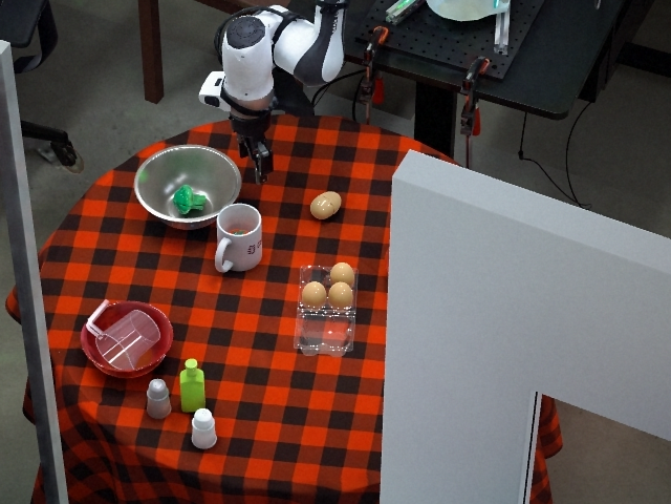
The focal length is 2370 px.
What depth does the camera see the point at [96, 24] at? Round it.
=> About 5.9 metres.
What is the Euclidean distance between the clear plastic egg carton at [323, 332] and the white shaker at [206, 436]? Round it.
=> About 0.3 metres.
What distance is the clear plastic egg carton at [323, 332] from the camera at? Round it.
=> About 4.3 metres.
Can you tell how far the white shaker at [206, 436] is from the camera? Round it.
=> About 4.1 metres.
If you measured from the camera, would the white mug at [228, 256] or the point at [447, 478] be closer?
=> The point at [447, 478].
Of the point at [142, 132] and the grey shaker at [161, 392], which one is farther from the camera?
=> The point at [142, 132].
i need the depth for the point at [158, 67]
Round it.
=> About 5.6 metres.
